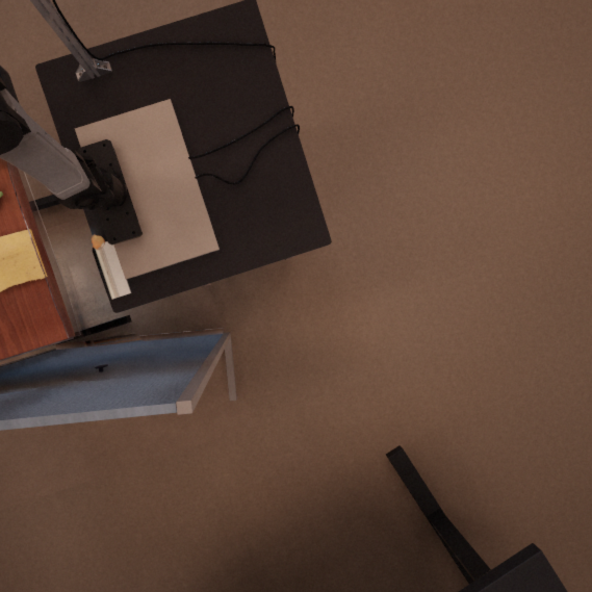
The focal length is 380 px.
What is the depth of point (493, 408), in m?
1.549
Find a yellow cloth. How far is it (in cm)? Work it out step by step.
Location: (2, 252)
Edge pixels: (5, 235), (21, 283)
Size in the image = √((21 - 5)² + (283 - 235)²) = 51 px
Physical size ≈ 10.2 cm
Depth = focal length × physical size / size in the image = 380 × 10.2 / 51 = 76.0 cm
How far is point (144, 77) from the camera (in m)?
0.773
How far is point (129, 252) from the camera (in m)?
0.774
